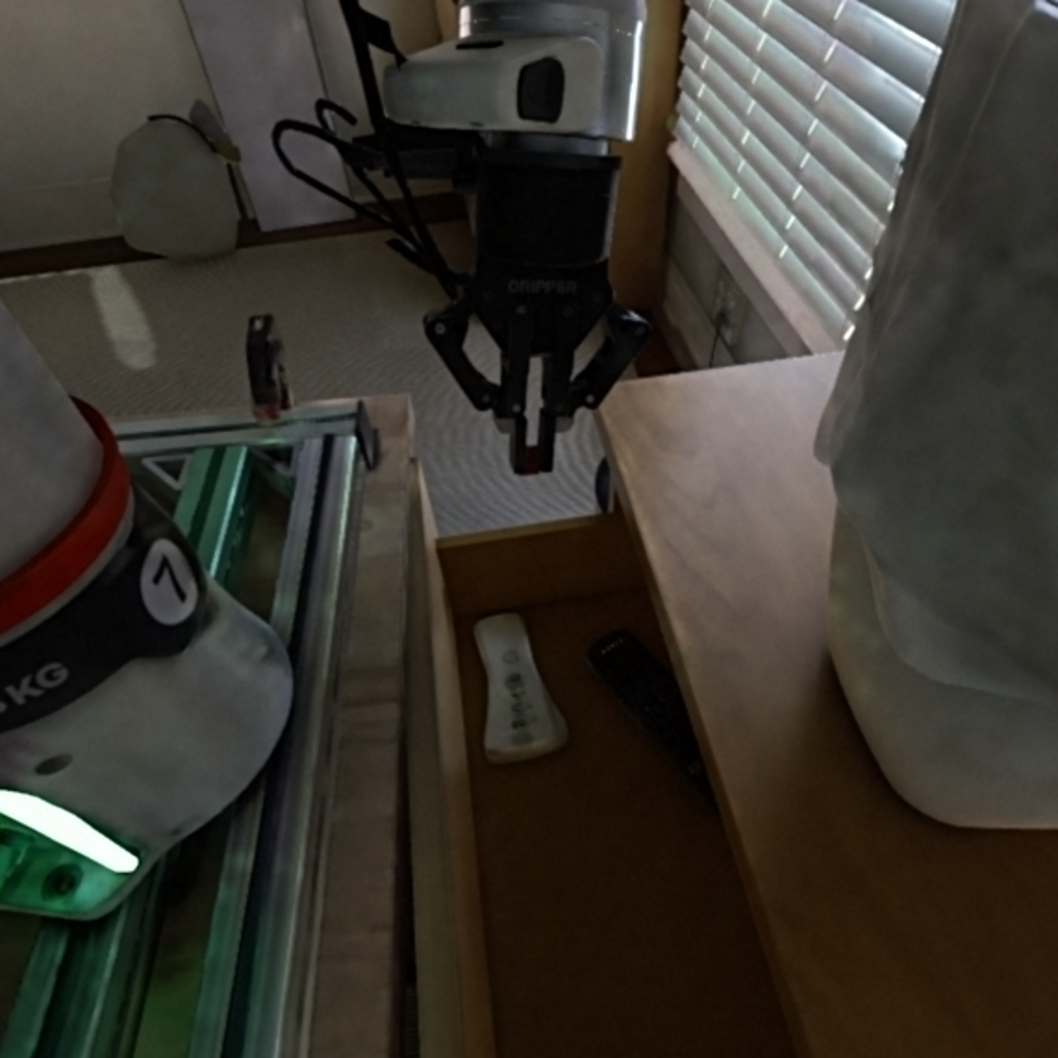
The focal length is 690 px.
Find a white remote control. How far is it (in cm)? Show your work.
Location: (517, 706)
Edge pixels: (501, 615), (530, 757)
Span in the image = √((530 - 501)² + (757 - 615)²) = 145 px
Real span ≈ 13.1 cm
Depth = focal length × real span / span in the image = 690 × 13.1 / 145 = 62.3 cm
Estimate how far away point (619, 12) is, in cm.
29.7
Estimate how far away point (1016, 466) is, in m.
0.141
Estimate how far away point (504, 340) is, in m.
0.385
